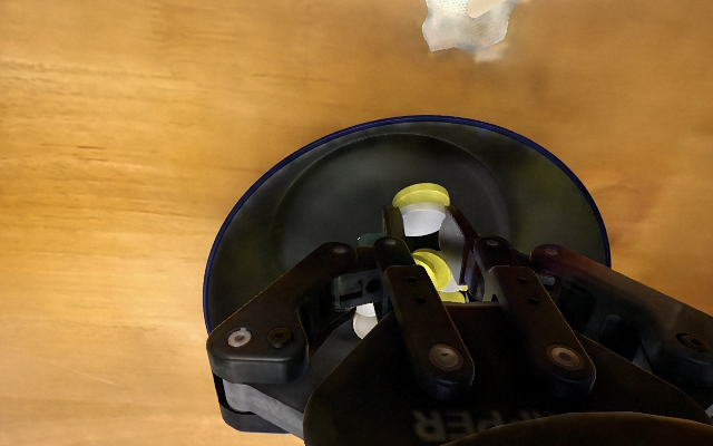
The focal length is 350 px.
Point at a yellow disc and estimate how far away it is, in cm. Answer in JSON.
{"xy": [406, 194], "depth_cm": 15.6}
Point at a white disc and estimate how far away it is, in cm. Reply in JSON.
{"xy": [428, 220], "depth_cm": 16.6}
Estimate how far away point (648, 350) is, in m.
0.090
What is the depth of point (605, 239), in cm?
13.5
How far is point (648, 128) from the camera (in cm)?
18.5
